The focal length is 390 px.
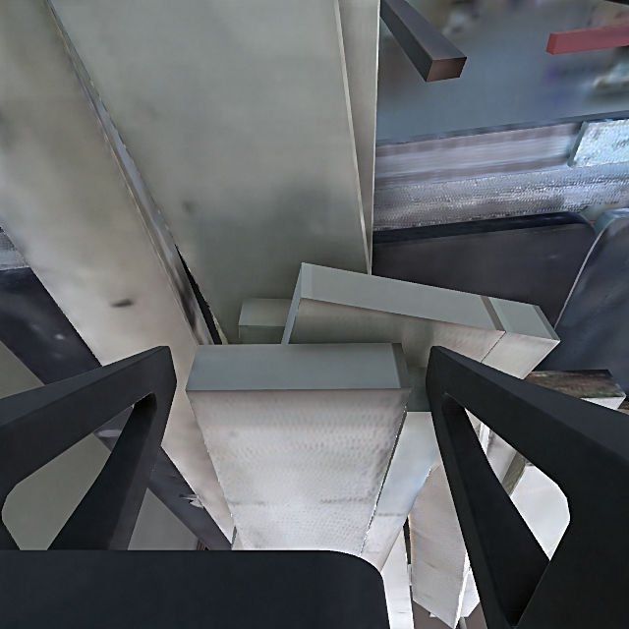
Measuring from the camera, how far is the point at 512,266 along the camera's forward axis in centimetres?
19.7

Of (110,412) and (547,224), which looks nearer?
(110,412)

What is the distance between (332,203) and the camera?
0.118 meters

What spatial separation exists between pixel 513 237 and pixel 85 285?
20.3 centimetres

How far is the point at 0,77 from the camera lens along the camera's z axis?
12.1 centimetres

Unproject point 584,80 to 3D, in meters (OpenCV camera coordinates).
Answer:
(0.577, -0.501, 0.825)

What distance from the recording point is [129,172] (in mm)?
148

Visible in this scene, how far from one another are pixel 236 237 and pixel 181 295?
0.077 metres

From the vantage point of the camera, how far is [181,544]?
1212 mm

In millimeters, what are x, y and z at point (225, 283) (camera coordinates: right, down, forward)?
(-32, -11, 139)

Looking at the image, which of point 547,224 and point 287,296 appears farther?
point 547,224

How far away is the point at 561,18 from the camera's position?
752 mm

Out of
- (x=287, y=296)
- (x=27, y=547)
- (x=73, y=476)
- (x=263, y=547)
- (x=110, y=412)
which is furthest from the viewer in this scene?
(x=73, y=476)

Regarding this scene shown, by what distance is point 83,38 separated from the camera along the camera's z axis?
8.9 cm

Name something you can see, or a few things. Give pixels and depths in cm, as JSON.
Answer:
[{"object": "pale wooden board", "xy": [329, 459], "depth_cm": 13.2}]

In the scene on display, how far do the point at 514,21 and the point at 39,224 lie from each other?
948 mm

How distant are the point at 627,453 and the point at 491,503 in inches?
1.88

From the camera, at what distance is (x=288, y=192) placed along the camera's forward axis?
0.115 metres
